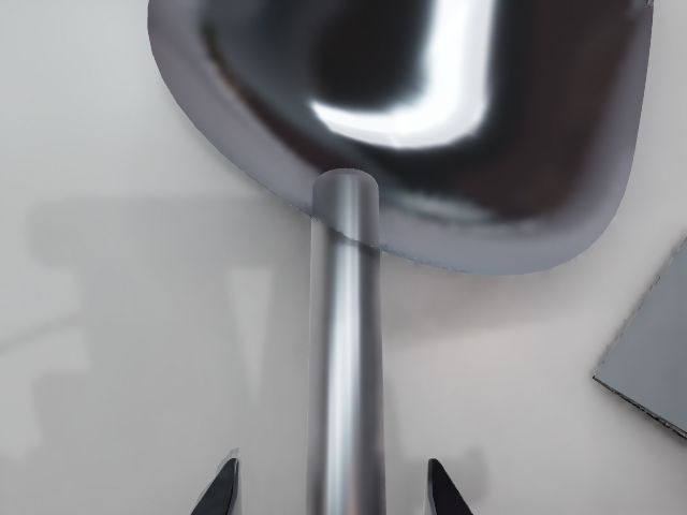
- the point at (113, 285) depth (from camera): 16 centimetres
- deeper object, the point at (354, 279) vs the point at (543, 394): the point at (543, 394)
- the point at (179, 165) distance from viewpoint: 16 centimetres
- the point at (269, 387) range from camera: 17 centimetres
- depth of the point at (246, 29): 15 centimetres
- camera range to the point at (201, 366): 17 centimetres
